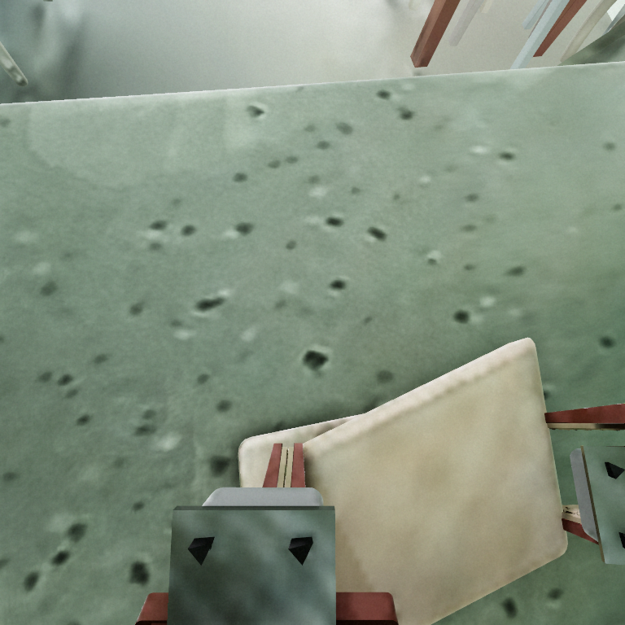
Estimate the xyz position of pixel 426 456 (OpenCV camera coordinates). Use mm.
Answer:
(47, 60, 157)

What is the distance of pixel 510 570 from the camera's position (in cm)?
15.0

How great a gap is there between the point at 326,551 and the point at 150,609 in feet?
0.164

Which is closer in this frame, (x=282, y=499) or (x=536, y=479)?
(x=282, y=499)

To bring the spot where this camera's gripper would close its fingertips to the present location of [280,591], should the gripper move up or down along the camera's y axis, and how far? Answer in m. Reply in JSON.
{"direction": "up", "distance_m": 0.019}

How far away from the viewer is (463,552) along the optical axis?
0.149 meters

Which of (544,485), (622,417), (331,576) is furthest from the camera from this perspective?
(544,485)

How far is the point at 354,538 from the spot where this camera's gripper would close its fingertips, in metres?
0.036

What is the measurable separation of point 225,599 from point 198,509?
0.014 metres

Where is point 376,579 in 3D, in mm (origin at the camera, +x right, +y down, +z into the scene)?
(24, 101, 142)

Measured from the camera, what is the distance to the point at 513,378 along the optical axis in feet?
0.566

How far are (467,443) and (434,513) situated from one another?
0.032m

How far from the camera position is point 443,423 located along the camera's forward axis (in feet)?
0.532

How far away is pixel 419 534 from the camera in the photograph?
0.149 meters

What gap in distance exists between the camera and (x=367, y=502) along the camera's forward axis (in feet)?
0.490

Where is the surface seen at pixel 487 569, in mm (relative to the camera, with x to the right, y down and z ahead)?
(69, 101, 149)

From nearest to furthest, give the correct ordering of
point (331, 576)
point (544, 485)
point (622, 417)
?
point (331, 576)
point (622, 417)
point (544, 485)

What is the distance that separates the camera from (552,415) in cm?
16.5

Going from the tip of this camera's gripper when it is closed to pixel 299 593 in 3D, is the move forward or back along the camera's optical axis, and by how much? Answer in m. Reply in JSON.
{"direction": "back", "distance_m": 0.093}

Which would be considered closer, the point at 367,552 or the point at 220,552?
the point at 220,552

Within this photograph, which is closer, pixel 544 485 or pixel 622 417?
pixel 622 417

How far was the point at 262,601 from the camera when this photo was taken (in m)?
0.061

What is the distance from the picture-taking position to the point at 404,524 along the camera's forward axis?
14.9 cm

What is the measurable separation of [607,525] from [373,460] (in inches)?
3.06

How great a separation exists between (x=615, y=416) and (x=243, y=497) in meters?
0.138

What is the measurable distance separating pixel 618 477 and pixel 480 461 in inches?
2.69

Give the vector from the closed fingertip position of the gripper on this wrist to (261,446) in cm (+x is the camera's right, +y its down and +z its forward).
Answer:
(-1.5, 0.0, 2.7)
